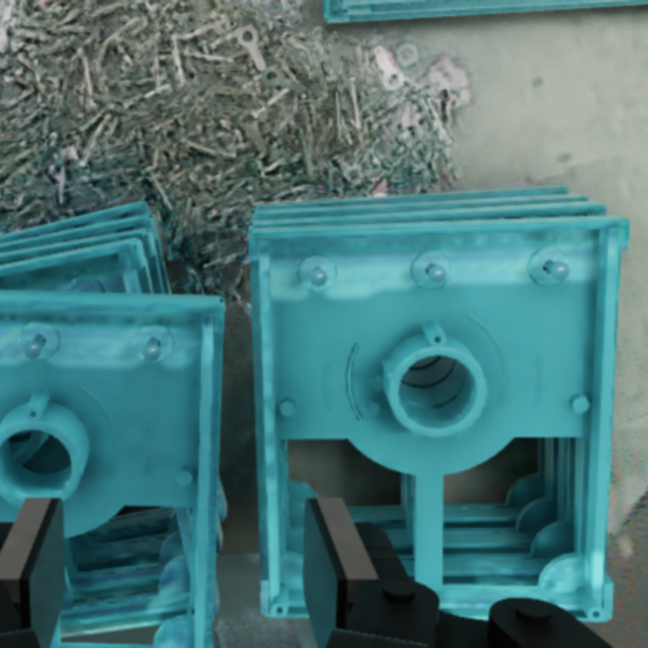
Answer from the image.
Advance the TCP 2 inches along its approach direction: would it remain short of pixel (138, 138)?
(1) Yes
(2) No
1
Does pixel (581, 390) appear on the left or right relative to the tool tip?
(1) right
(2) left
1
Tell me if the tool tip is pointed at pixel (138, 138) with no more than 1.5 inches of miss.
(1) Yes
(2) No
2
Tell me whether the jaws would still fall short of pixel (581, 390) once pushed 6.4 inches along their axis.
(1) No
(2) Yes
1
